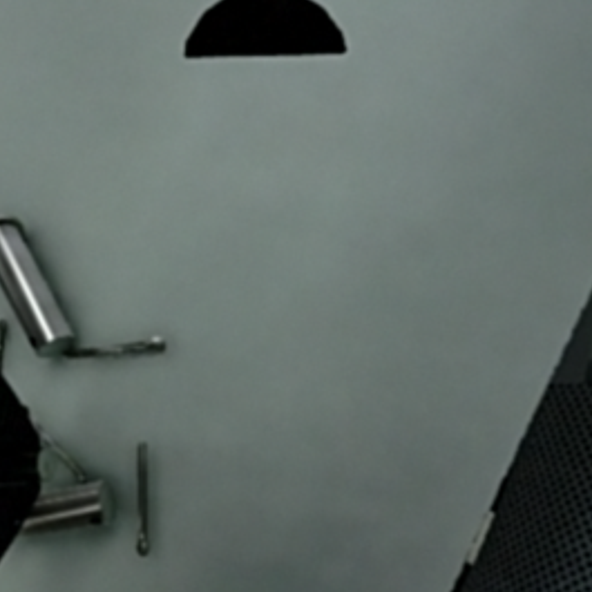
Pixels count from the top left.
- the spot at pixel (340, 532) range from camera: 206 mm.
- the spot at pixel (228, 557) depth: 207 mm.
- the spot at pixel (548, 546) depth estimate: 237 mm.
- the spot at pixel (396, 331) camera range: 230 mm.
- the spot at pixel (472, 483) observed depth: 209 mm.
